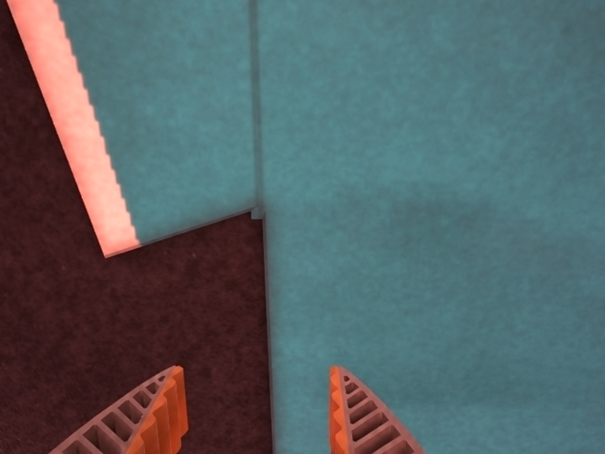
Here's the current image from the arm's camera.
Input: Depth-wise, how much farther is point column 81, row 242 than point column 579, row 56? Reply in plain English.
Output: From the camera, point column 81, row 242 is more distant than point column 579, row 56 by 2.0 cm.
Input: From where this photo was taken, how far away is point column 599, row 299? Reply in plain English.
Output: Point column 599, row 299 lies at roughly 12.3 cm from the camera.
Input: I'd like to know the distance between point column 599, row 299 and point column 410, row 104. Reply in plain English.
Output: Taking depth into account, point column 599, row 299 and point column 410, row 104 are 8.6 cm apart.
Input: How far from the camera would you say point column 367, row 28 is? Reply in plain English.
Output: The distance between the lens and point column 367, row 28 is 10.4 cm.
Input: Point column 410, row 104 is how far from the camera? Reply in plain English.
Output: The depth of point column 410, row 104 is 10.8 cm.
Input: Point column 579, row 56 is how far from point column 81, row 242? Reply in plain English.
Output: The vector from point column 81, row 242 to point column 579, row 56 has a length of 15.4 cm.
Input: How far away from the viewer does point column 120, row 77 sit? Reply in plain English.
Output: The camera depth at point column 120, row 77 is 10.8 cm.
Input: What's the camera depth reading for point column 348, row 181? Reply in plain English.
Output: Relative to the camera, point column 348, row 181 sits at a depth of 11.4 cm.
